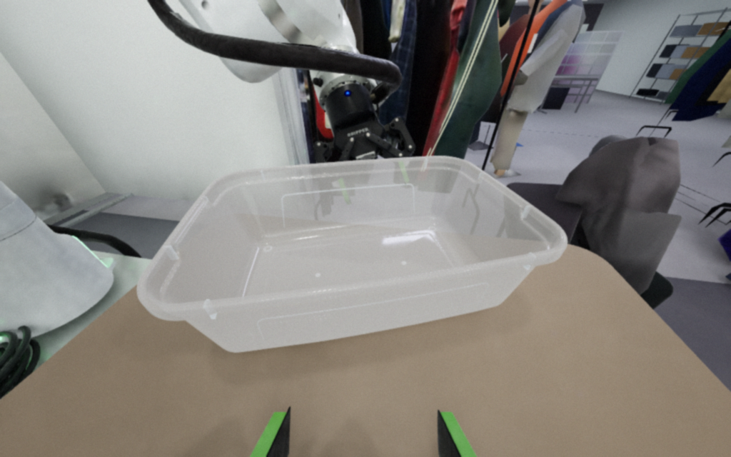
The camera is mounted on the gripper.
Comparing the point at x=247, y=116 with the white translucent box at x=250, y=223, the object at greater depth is the point at x=247, y=116.
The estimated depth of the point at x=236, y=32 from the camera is 30 centimetres.
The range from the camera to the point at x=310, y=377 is 20 centimetres.
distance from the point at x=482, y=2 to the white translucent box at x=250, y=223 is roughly 125 centimetres
